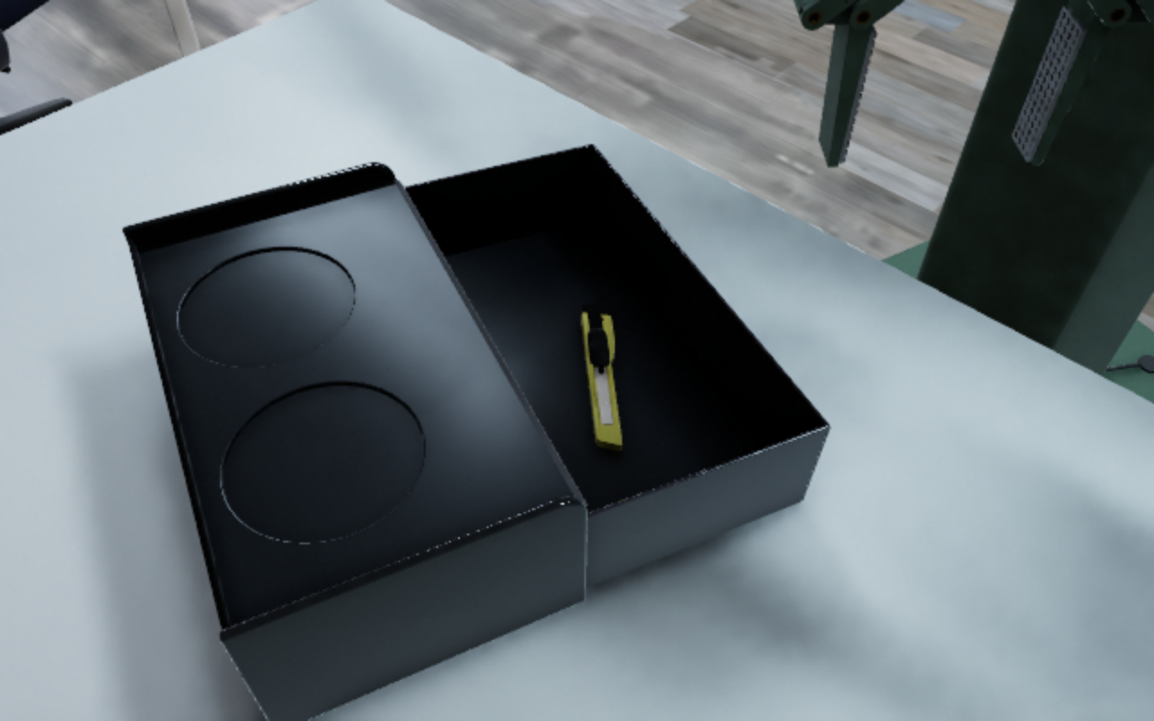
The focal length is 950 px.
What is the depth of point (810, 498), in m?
0.47
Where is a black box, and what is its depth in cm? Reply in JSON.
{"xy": [327, 492], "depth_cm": 38.5}
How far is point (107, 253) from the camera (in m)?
0.59
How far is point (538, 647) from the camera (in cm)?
41.3
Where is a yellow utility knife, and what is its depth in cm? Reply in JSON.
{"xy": [601, 337], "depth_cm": 51.9}
